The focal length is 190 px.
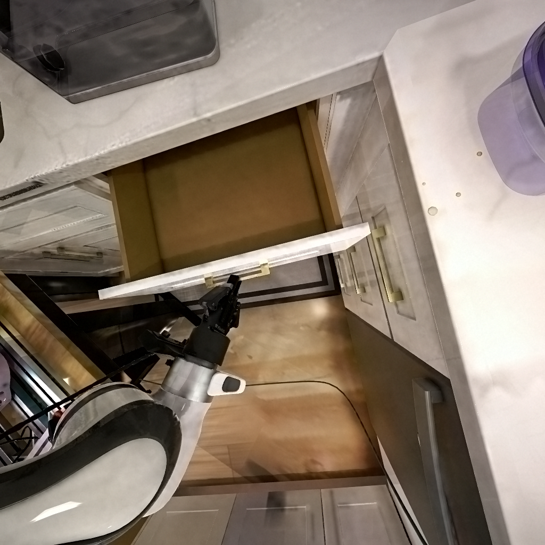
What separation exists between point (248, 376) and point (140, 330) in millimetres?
672

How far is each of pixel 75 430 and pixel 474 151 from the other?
0.534 metres

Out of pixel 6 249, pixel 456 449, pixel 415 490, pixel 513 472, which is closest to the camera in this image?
pixel 513 472

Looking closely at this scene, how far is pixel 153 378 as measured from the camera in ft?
4.306

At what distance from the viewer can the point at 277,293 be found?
1.188m

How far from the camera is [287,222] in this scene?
0.475m

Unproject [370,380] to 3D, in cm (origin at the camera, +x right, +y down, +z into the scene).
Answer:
(41.0, 45.4, 81.4)

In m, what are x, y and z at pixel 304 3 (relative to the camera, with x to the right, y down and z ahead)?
(0.045, -0.382, 0.276)

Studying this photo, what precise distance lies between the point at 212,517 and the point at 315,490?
1.776 ft

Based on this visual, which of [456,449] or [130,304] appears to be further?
[130,304]

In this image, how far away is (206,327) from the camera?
343 mm

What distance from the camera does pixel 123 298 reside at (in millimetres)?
1364

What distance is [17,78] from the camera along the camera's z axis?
1.159 feet

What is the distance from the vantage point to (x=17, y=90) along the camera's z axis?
0.353 meters

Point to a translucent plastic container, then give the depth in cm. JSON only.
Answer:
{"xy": [520, 151], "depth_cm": 20.6}

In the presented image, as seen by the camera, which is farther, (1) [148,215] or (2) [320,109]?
(1) [148,215]

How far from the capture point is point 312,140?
387mm

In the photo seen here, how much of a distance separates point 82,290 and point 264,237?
1326 millimetres
